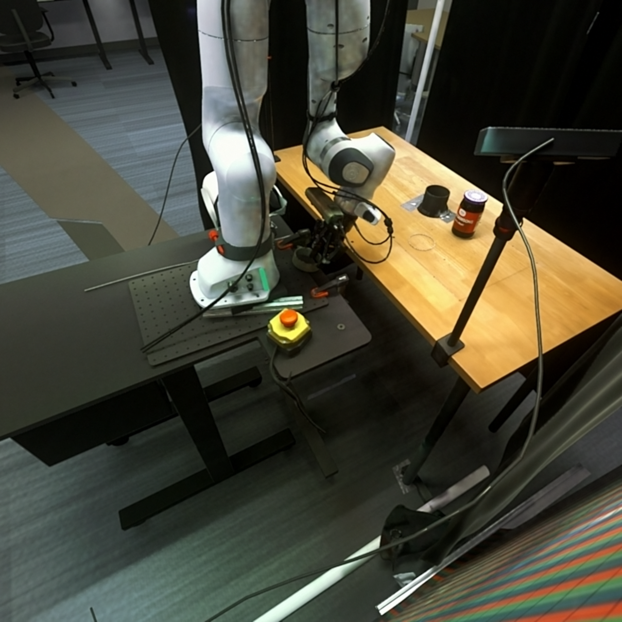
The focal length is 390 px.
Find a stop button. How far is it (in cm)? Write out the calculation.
Pixel: (295, 328)
Opposite edges: (272, 318), (305, 345)
Span in the image = √((305 − 272)² + (345 − 318)²) = 43 px
Physical span ≈ 10.1 cm
Depth = focal length × physical span / span in the image = 390 × 10.1 / 43 = 91.6 cm
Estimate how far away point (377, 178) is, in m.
0.901
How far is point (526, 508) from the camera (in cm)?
139.9
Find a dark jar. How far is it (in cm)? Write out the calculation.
Pixel: (465, 225)
Opposite edges: (460, 238), (473, 203)
Span in the image = √((473 − 460)² + (238 − 203)²) = 37 px
Physical span ≈ 11.3 cm
Depth = focal length × physical span / span in the image = 390 × 11.3 / 37 = 119.1 cm
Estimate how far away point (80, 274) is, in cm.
107.9
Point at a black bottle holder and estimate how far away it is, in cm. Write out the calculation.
Pixel: (438, 199)
Opposite edges: (428, 217), (442, 186)
Span in the image = √((442 − 428)² + (217 − 186)²) = 34 px
Physical span ≈ 11.3 cm
Depth = focal length × physical span / span in the image = 390 × 11.3 / 34 = 129.6 cm
